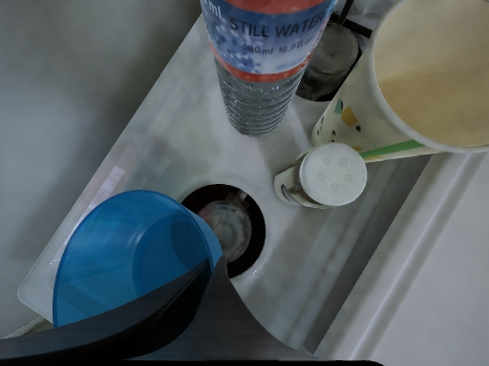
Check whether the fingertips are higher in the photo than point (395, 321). Yes.
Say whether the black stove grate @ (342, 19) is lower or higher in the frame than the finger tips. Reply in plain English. In the frame, the black stove grate @ (342, 19) appears higher than the finger tips.
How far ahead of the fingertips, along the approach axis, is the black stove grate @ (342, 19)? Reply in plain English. The black stove grate @ (342, 19) lies ahead of the gripper tips, along the gripper axis, by 162 millimeters.
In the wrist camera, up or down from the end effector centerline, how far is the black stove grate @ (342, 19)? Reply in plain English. In the wrist camera image, the vertical offset of the black stove grate @ (342, 19) from the gripper's pointing line is 155 millimeters up.
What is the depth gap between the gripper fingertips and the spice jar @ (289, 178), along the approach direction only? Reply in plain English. In the gripper's forward direction, the gap from the tips to the spice jar @ (289, 178) measures 34 millimeters.
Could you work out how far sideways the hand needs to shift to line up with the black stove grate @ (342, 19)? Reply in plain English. The horizontal offset in the image from the tool tip to the black stove grate @ (342, 19) is 116 millimeters right.
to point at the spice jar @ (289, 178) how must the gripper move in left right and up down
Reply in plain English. The sideways and vertical offset from the gripper's axis to the spice jar @ (289, 178) is 50 millimeters right and 43 millimeters up.
